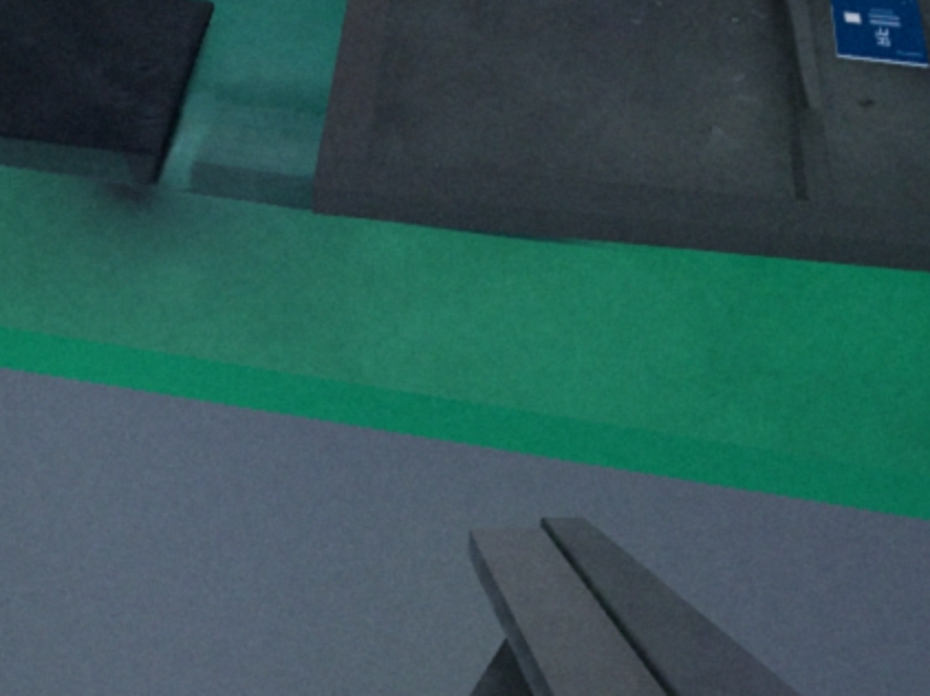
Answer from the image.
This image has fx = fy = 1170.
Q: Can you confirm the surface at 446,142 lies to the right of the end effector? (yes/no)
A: yes
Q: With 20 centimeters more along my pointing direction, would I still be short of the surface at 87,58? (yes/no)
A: yes
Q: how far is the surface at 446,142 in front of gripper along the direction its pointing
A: Approx. 35.2 centimeters.
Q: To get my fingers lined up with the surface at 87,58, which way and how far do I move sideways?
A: It comes to 8.2 centimeters left.
